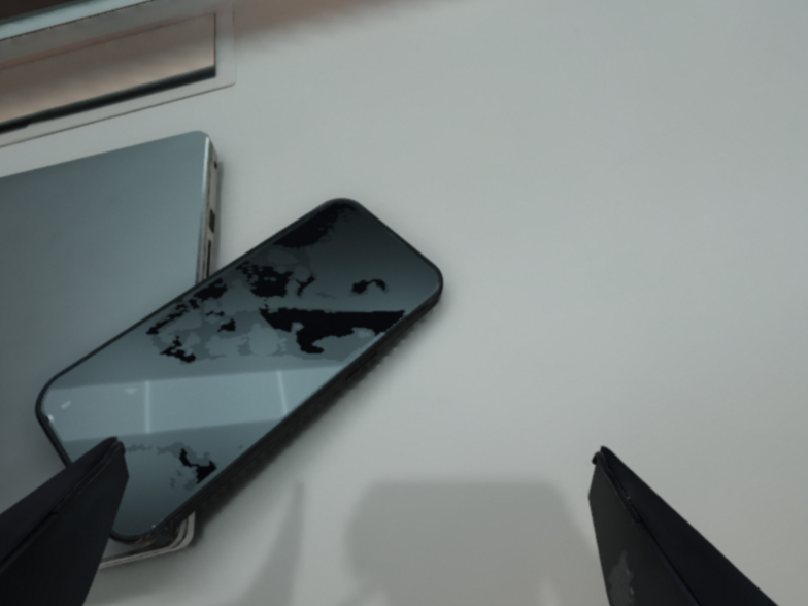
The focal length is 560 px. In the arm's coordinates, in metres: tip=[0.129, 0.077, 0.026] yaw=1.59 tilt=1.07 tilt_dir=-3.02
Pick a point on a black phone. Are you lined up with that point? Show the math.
Black phone: pixel (208, 347)
Spot straight below the gripper: (436, 557)
Offset right in the image ≈ -0.092 m
Offset up in the image ≈ 0.074 m
Image right, in the arm's axes = (cos(yaw), sin(yaw)) = (cos(1.59), sin(1.59)) = (-0.019, 1.000)
Image up, in the arm's axes = (-sin(yaw), cos(yaw)) = (-1.000, -0.019)
Move = offset right × image right + offset up × image up = -0.092 × (-0.019, 1.000) + 0.074 × (-1.000, -0.019) = (-0.072, -0.093) m
Goal = tip + move = (0.129, 0.077) + (-0.072, -0.093) = (0.057, -0.016) m
Distance to move = √((-0.072)² + (-0.093)²) = 0.118 m
Lined up (within 0.02 m)? 0.118 ≥ 0.02, so no
